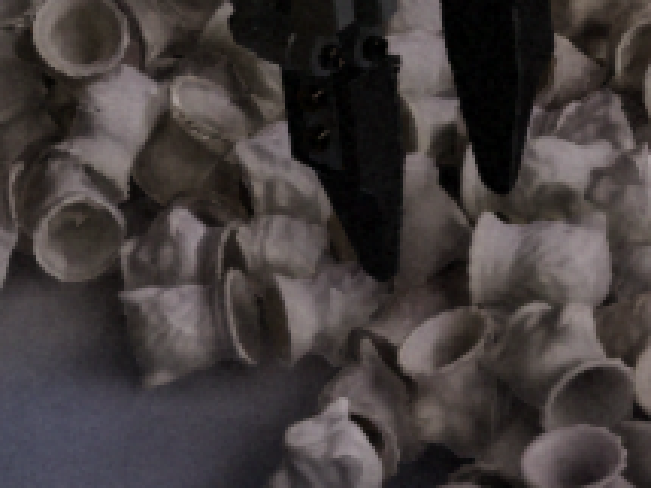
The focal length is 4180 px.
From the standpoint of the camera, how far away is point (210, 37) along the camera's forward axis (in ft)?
3.615

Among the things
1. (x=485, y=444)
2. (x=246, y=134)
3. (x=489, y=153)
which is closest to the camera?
(x=489, y=153)

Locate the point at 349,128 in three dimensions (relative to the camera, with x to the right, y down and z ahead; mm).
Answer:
(5, -24, 858)

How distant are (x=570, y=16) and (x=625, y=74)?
0.037 m

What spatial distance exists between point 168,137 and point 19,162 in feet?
0.137

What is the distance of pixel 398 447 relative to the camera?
100.0cm

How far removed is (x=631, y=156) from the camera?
39.66 inches

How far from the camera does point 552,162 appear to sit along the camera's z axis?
1.014 metres

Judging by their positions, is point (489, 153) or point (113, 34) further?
point (113, 34)

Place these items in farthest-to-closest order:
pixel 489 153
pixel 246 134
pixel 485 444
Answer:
pixel 246 134
pixel 485 444
pixel 489 153

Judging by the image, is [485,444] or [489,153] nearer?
[489,153]

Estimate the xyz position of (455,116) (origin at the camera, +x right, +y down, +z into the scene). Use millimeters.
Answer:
(33, -32, 1058)

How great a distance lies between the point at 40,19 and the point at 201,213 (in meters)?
0.067

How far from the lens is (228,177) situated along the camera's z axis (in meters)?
1.077

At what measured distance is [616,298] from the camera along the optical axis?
3.312 feet

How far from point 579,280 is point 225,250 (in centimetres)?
11.7

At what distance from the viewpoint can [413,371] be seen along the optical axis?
987 millimetres

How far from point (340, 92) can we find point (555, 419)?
14.5 centimetres

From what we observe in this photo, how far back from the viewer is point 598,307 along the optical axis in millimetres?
1014

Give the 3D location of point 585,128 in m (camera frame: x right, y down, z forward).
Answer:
(0.064, -0.028, 1.035)

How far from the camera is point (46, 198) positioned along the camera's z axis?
1.089 meters

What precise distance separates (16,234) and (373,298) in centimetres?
10.5

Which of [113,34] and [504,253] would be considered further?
[113,34]
